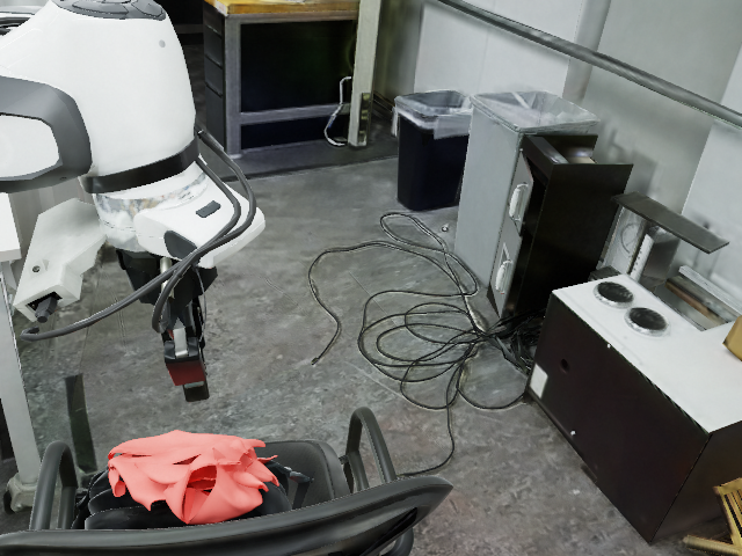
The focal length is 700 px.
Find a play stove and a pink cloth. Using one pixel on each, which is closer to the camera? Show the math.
Play stove: at (610, 352), depth ≈ 191.8 cm
Pink cloth: at (164, 474), depth ≈ 83.0 cm
Comparison: 83.0 < 191.8
Closer to the camera: pink cloth
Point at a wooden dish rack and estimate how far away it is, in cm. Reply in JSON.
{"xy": [729, 540], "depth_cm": 183.3}
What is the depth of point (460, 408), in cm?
228.9
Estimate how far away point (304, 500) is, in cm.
135.7
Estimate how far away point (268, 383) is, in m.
2.297
